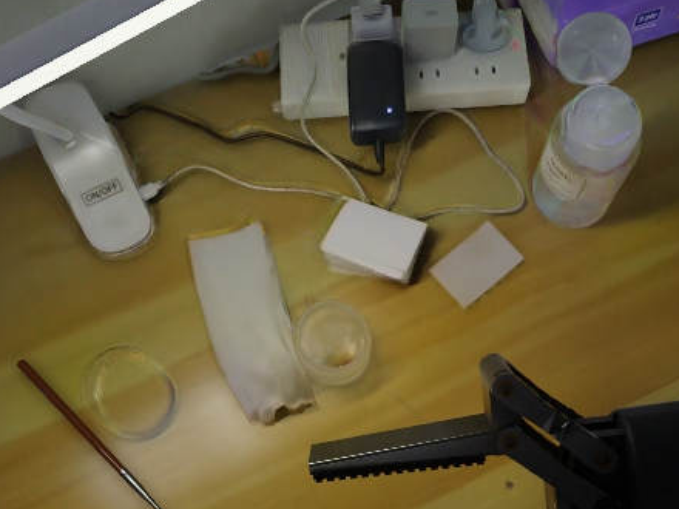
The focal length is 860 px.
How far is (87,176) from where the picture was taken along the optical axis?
612 mm

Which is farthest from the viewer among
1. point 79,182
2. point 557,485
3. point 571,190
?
point 79,182

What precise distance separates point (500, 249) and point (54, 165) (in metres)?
0.322

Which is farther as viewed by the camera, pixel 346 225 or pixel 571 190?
pixel 346 225

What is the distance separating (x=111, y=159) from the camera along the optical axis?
2.012 ft

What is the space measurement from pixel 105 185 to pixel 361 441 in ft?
1.186

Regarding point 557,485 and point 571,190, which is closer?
point 557,485

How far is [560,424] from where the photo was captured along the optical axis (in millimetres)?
302

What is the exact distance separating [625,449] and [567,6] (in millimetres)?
408

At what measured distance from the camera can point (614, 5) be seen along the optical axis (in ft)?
2.042

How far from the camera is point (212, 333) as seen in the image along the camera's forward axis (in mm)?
607

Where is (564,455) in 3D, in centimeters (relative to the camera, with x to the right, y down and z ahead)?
(8.5, 7.6, 32.3)

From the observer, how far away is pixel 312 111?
65.6 cm

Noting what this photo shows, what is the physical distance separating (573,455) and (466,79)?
0.392 m

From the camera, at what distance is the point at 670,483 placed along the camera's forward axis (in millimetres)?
298

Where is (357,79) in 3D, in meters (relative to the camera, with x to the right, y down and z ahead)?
(0.013, -0.124, 0.610)

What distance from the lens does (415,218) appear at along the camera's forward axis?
63.4 centimetres

